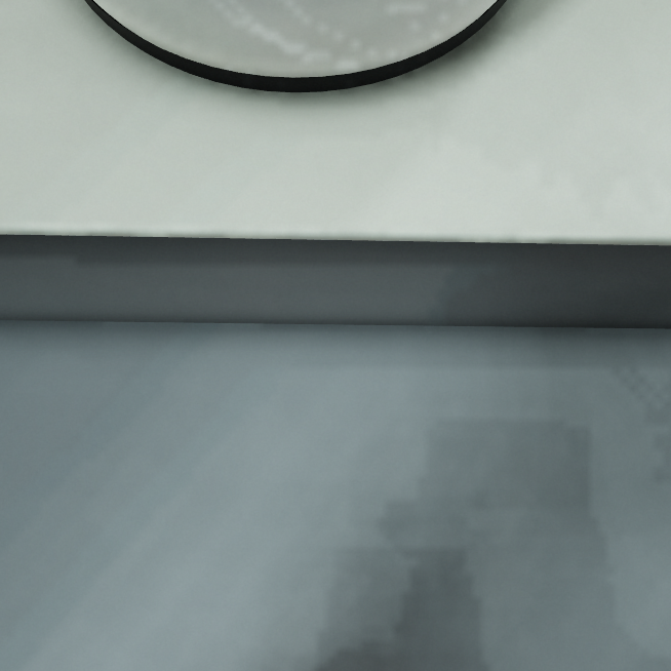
**Question:** Pixel column 134, row 617 or pixel column 581, row 57, which one's closer? Format: JSON
**Answer:** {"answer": "pixel column 581, row 57"}

**Question:** Can you estimate how far pixel column 212, row 81 is from pixel column 258, row 635 in centimeters? Format: JSON
**Answer:** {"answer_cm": 10.9}

**Question:** Pixel column 468, row 621 is how far from the camera in centimeters? Format: JSON
**Answer:** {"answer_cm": 15.7}

